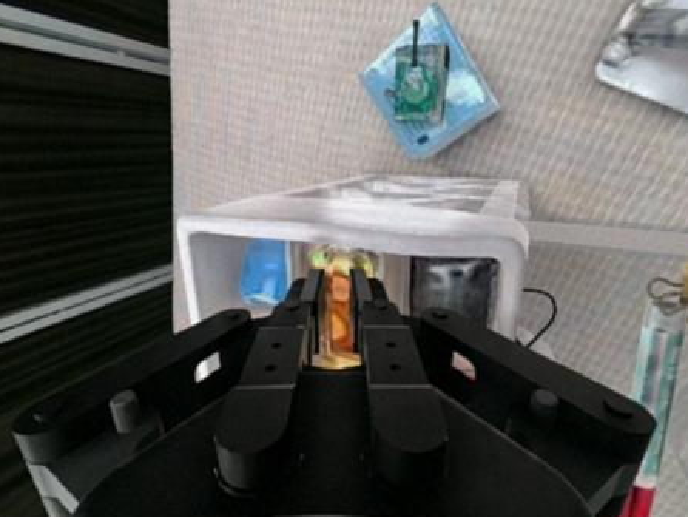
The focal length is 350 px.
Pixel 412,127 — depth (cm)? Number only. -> 27.9
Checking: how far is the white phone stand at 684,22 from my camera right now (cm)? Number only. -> 21.4
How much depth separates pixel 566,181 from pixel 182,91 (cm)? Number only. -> 15.7
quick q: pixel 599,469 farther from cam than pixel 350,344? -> No.
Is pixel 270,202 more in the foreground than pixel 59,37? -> Yes.
